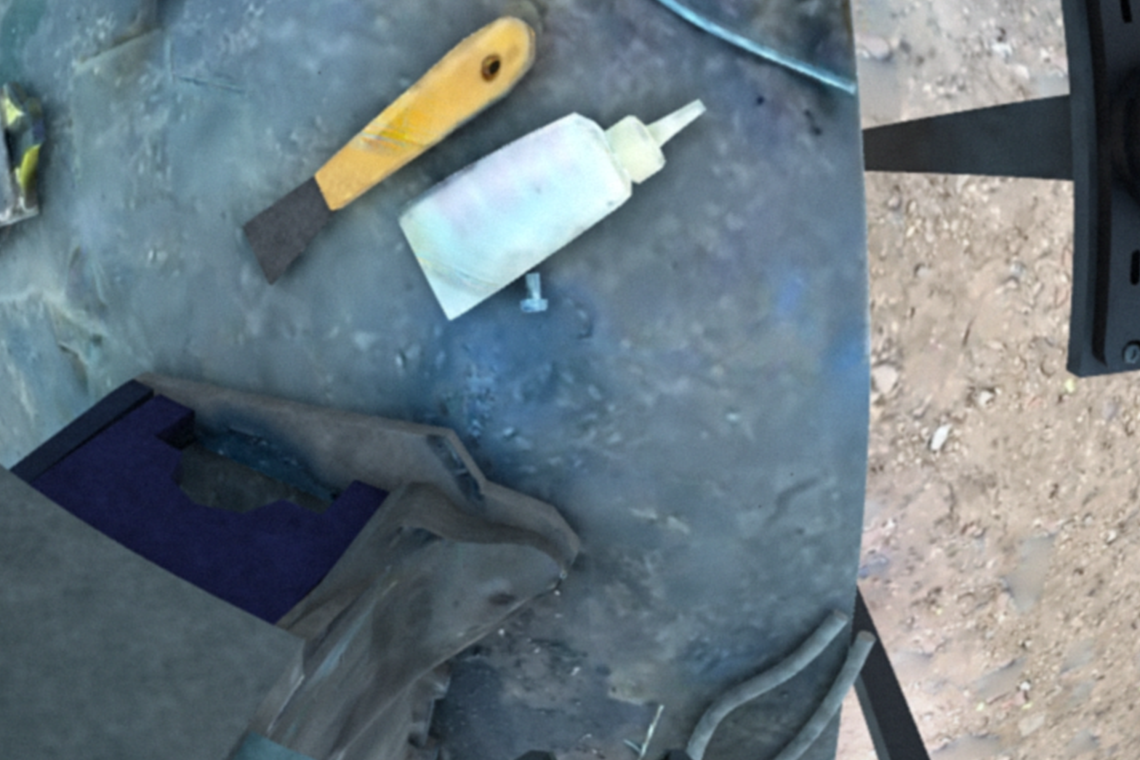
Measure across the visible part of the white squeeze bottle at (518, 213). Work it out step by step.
Actual size ≈ 4.4 cm
Opposite edges: (483, 157), (546, 257)
Apparent size = √((546 - 483)² + (257 - 157)²) = 118 px
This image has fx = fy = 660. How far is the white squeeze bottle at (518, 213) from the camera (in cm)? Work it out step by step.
Distance from the camera = focal length · actual size / apparent size = 660 · 4.4 / 118 = 24.6 cm
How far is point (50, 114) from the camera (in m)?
0.235
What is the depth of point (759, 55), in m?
0.232
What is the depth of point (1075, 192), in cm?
24.2
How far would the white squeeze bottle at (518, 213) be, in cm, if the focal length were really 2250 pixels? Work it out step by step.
Distance from the camera = focal length · actual size / apparent size = 2250 · 4.4 / 118 = 83.9 cm
